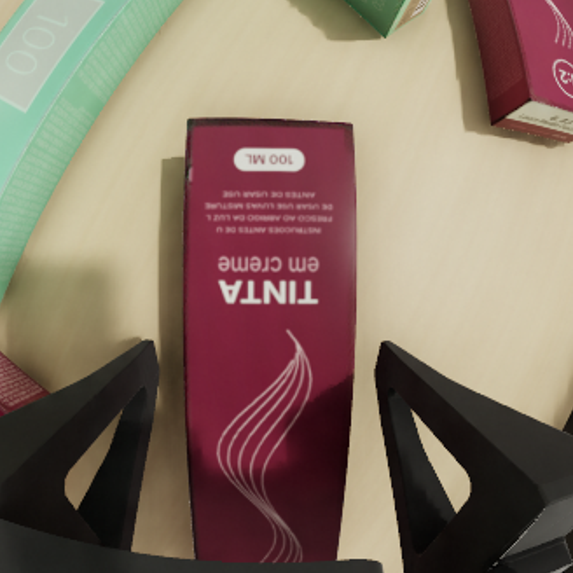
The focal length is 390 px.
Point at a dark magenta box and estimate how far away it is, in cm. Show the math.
Position in the image: (269, 495)
Endpoints: (183, 339), (356, 339)
Size in the image = 356 - 183 = 173 px
True size: about 4.7 cm
Depth = focal length * true size / size in the image = 390 * 4.7 / 173 = 10.6 cm
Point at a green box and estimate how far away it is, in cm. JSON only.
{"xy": [14, 166], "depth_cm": 10.6}
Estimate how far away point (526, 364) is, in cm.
13.4
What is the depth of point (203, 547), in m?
0.101
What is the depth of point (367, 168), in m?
0.137
